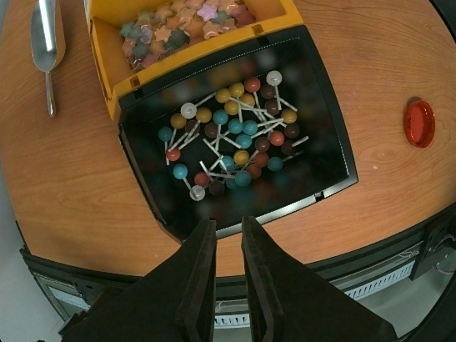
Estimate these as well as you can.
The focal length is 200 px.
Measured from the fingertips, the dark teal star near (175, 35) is 18.0 centimeters away.
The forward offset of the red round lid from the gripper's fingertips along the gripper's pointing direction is 11.9 centimeters.
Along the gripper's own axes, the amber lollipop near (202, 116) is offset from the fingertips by 2.2 centimeters to the left, 3.0 centimeters up and 11.1 centimeters forward.
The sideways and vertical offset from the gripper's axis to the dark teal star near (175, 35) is 5.0 centimeters to the left and 11.0 centimeters up.
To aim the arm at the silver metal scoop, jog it 25.5 centimeters to the left and 14.4 centimeters up.
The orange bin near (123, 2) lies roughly 22.1 centimeters from the fingertips.
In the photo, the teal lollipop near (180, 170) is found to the left of the gripper.
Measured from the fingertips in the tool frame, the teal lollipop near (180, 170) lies 4.5 centimeters to the left, 2.0 centimeters down and 9.9 centimeters forward.
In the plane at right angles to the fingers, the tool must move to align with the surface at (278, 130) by 5.1 centimeters to the right and 1.5 centimeters up.
